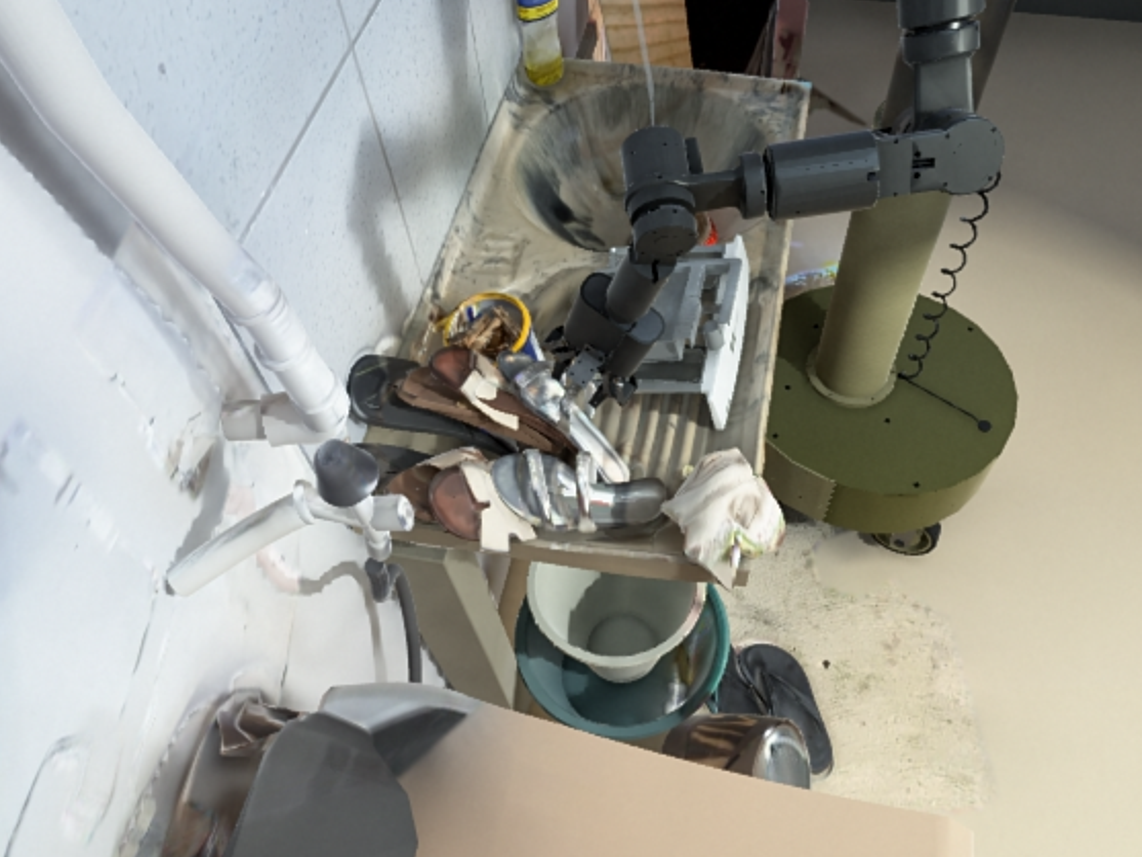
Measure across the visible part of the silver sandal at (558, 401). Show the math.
Actual span ~ 22.7 cm
Opposite edges: (508, 350), (629, 474)
Span in the image = sqrt((629 - 508)**2 + (474 - 350)**2) = 173 px
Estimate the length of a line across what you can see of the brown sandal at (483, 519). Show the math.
Actual span ~ 12.0 cm
Opposite edges: (451, 465), (503, 553)
Span in the image = sqrt((503 - 451)**2 + (553 - 465)**2) = 102 px
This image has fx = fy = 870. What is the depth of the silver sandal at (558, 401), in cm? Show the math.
Depth = focal length * actual span / span in the image = 870 * 22.7 / 173 = 114.2 cm
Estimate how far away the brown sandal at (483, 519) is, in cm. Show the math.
Depth = focal length * actual span / span in the image = 870 * 12.0 / 102 = 102.4 cm
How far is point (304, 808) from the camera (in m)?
0.74
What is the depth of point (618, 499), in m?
1.11
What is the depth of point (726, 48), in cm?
196.0
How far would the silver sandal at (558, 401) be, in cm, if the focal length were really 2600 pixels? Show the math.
Depth = focal length * actual span / span in the image = 2600 * 22.7 / 173 = 341.2 cm
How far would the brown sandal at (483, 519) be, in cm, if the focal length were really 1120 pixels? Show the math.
Depth = focal length * actual span / span in the image = 1120 * 12.0 / 102 = 131.8 cm
